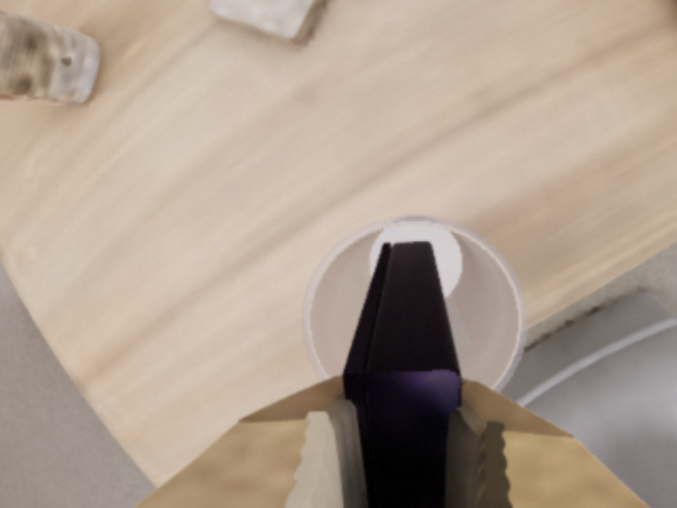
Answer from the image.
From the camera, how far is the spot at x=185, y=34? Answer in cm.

29.7 centimetres

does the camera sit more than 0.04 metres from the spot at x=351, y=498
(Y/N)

Y

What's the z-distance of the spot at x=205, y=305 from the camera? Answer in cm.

33.7 centimetres

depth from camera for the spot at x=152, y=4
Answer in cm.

29.6 centimetres

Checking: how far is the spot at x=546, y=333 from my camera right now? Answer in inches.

29.3 inches

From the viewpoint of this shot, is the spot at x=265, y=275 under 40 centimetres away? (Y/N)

Y

